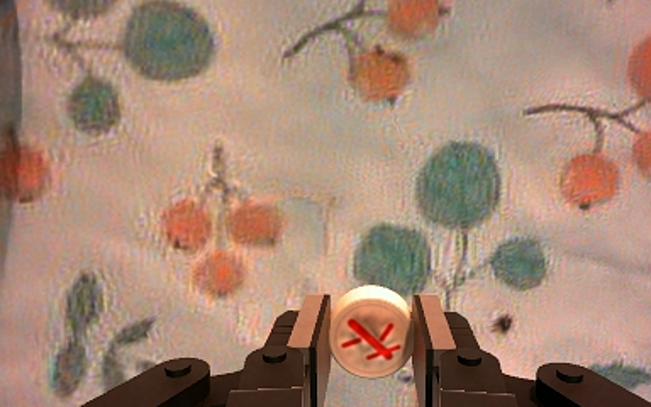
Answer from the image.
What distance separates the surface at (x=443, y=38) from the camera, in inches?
approx. 8.0 inches

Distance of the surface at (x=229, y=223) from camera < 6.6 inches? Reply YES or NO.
NO

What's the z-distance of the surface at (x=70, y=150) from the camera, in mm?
approx. 222 millimetres

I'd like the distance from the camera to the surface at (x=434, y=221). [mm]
approx. 215 millimetres

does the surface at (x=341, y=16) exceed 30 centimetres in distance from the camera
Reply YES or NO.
NO

